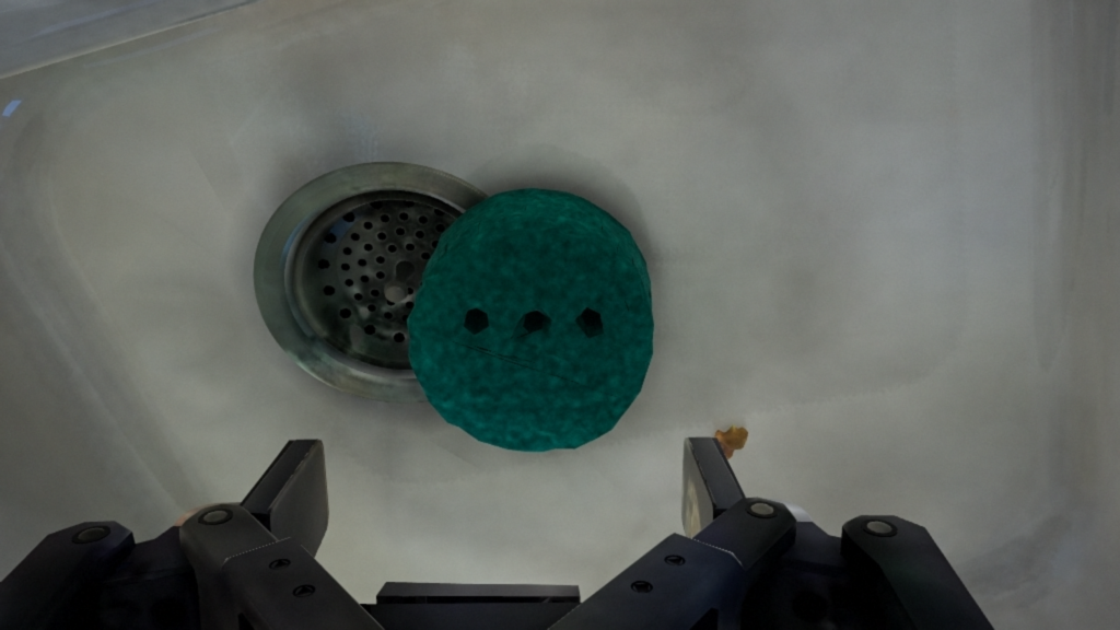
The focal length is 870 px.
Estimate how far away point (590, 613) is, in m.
0.12
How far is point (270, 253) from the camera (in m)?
0.35
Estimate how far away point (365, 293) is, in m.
0.38
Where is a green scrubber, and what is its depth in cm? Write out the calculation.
Position in the image: (489, 307)
Edge pixels: (493, 445), (576, 195)
Span in pixels = sqrt((576 - 493)^2 + (445 - 195)^2) = 263 px
Actual span: about 10.0 cm
Depth = focal length * actual span / span in pixels = 870 * 10.0 / 263 = 33.1 cm
